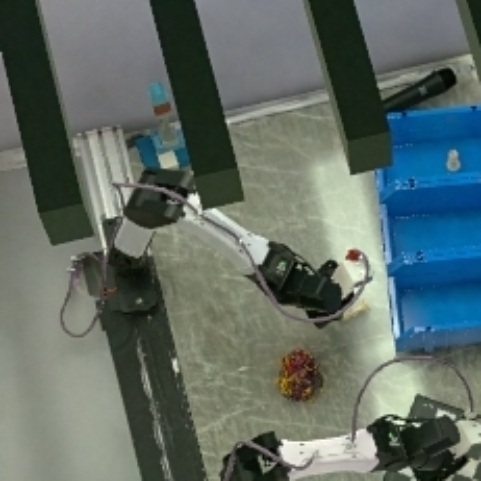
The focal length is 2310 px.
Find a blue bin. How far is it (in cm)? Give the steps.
Pixel: (419, 298)
Opposite edges: (448, 254), (458, 343)
Apparent size = sqrt((458 - 448)**2 + (343 - 254)**2) = 90 px
Physical size ~ 17.0 cm
Depth = focal length * physical size / apparent size = 2310 * 17.0 / 90 = 436.3 cm
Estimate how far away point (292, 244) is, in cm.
446.8
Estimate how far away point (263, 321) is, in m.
4.418
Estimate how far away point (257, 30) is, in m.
4.311
